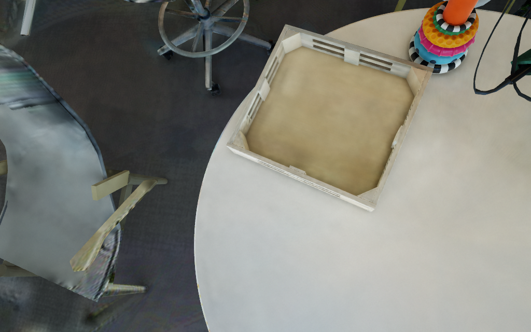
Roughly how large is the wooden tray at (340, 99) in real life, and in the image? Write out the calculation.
Physical size ≈ 29.9 cm
Opposite edges: (258, 79), (403, 140)
Apparent size = √((403 − 258)² + (140 − 79)²) = 157 px
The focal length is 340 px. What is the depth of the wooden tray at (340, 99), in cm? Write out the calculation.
Distance = focal length × physical size ÷ apparent size = 340 × 29.9 ÷ 157 = 64.8 cm
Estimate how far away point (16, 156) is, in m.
1.55
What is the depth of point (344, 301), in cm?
60.7
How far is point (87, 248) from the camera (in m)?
1.34
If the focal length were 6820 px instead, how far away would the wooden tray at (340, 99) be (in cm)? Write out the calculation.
Distance = focal length × physical size ÷ apparent size = 6820 × 29.9 ÷ 157 = 1298.8 cm
